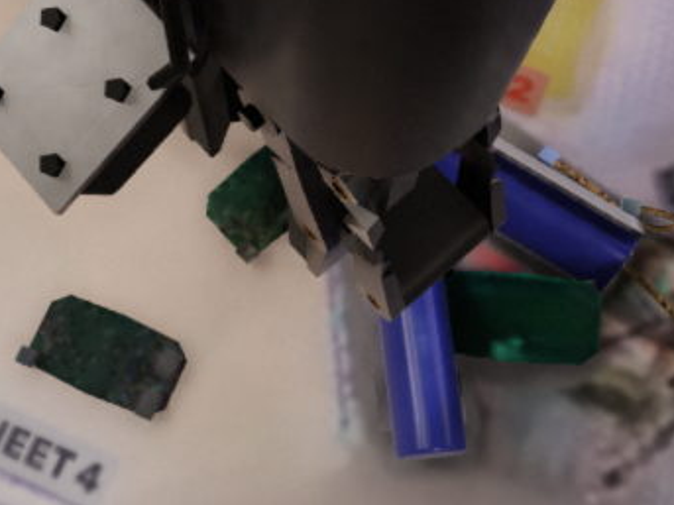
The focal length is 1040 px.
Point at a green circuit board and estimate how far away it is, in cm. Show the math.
Pixel: (148, 380)
Endpoints: (39, 324), (176, 386)
Size in pixels = sqrt((176 - 39)^2 + (386 - 324)^2) = 150 px
True size: about 4.3 cm
Depth = focal length * true size / size in pixels = 1040 * 4.3 / 150 = 29.8 cm
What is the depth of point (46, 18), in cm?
16.1
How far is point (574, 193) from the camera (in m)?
0.278
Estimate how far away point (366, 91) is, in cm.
12.8
